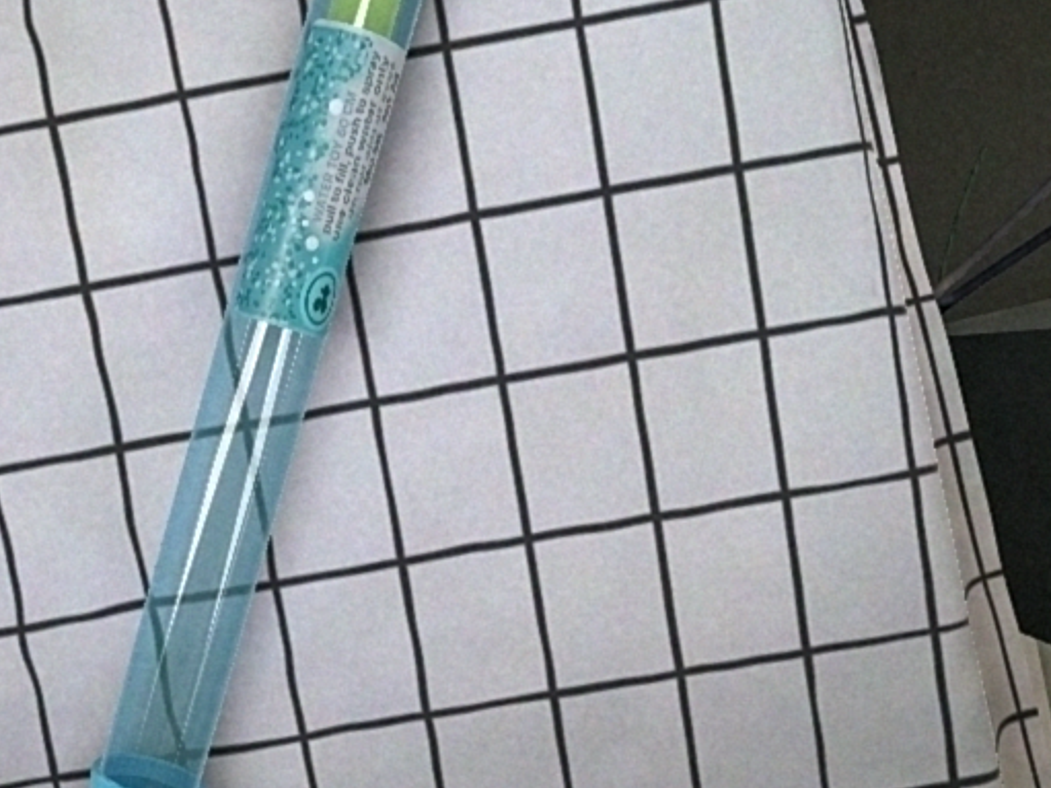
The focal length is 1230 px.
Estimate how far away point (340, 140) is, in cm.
32.2
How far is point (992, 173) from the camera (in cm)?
84.2
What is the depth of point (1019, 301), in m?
0.851
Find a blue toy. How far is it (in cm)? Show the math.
Location: (383, 1)
Edges: (201, 399), (300, 427)
Size in the image = sqrt((300 - 201)^2 + (427 - 399)^2) = 103 px
Real size ≈ 2.8 cm
Distance = focal length * real size / size in the image = 1230 * 2.8 / 103 = 33.4 cm
